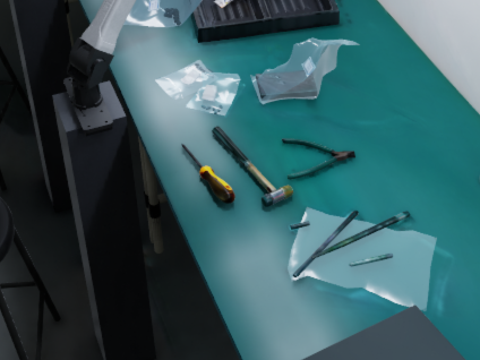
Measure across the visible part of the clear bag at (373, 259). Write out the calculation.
Actual size ≈ 25.4 cm
Edges: (294, 241), (430, 273)
Size in pixels = √((430 - 294)² + (273 - 241)²) = 140 px
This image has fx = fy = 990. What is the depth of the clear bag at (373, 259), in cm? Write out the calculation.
Distance = focal length · actual size / size in pixels = 990 · 25.4 / 140 = 179.6 cm
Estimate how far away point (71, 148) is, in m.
2.24
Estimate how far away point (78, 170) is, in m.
2.29
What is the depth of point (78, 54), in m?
2.19
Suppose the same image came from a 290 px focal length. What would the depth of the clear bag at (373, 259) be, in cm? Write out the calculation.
Distance = focal length · actual size / size in pixels = 290 · 25.4 / 140 = 52.6 cm
